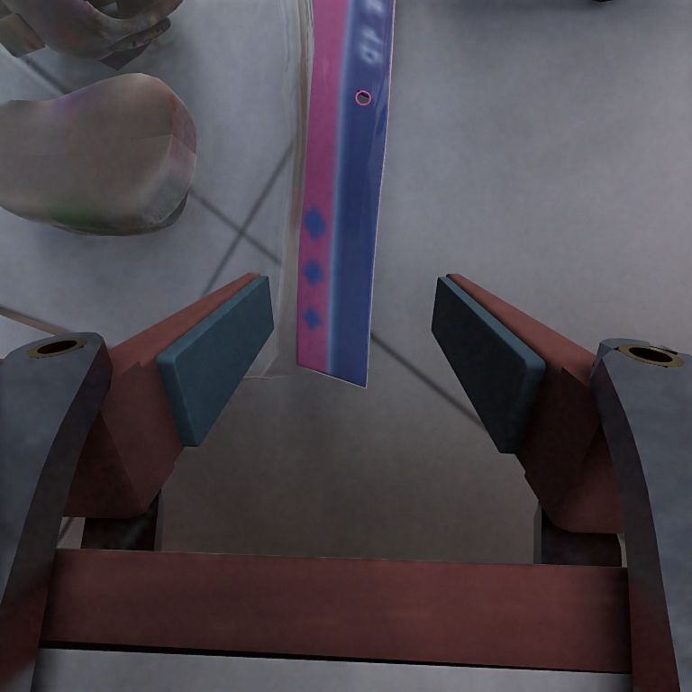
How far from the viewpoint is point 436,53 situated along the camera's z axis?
0.556 ft

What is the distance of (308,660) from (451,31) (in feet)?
0.812

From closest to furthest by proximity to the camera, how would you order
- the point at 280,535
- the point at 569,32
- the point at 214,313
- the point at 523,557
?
the point at 214,313 < the point at 569,32 < the point at 523,557 < the point at 280,535

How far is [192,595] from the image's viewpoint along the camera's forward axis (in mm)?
19

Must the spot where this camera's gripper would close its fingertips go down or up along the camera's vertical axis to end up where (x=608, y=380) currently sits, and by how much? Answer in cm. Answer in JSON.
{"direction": "down", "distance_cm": 2.0}

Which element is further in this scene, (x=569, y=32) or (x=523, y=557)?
(x=523, y=557)

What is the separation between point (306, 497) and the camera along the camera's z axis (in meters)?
0.249

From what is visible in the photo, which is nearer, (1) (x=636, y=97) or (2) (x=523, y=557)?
(1) (x=636, y=97)

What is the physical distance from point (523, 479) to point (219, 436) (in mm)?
232

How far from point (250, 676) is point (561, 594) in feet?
0.061

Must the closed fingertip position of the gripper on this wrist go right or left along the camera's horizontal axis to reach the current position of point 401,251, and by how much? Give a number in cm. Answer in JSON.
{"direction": "right", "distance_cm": 3.3}

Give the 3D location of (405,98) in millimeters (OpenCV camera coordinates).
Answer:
(35, -143, 177)

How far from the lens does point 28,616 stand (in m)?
0.016

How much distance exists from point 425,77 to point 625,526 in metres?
0.225

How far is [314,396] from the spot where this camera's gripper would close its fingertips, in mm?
133

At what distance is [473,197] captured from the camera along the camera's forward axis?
18.2 cm

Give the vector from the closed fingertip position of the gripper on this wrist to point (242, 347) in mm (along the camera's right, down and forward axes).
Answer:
(-29, 17, -30)

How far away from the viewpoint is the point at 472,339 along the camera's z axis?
70 millimetres

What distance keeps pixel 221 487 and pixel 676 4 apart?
409 millimetres

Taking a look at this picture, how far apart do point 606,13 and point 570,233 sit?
10.5 centimetres

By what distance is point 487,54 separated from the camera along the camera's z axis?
0.544 ft

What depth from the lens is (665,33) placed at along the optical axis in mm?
152

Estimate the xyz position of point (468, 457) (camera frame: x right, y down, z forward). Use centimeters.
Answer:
(8.8, 7.9, 21.8)

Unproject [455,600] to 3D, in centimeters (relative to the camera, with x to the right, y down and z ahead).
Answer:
(0.7, 1.6, 1.9)

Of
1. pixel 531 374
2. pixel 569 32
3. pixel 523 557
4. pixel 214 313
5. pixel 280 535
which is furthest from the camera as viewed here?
pixel 280 535

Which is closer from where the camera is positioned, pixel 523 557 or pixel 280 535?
pixel 523 557

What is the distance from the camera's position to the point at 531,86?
16.5 cm
